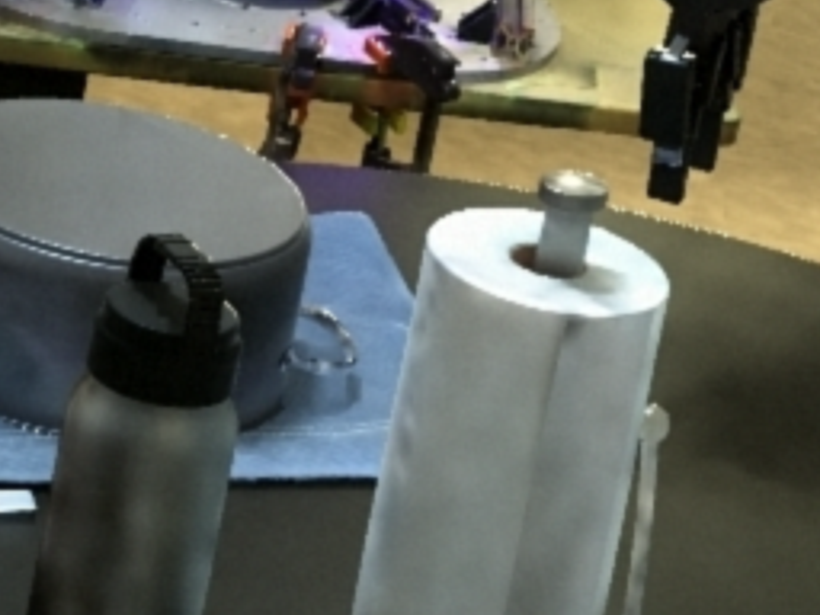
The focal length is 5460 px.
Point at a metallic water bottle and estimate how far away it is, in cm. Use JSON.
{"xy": [148, 520], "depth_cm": 267.3}
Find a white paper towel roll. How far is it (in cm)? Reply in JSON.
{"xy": [456, 536], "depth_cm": 270.8}
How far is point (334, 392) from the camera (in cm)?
320.8
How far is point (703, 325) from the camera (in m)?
3.44
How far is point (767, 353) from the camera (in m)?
3.42
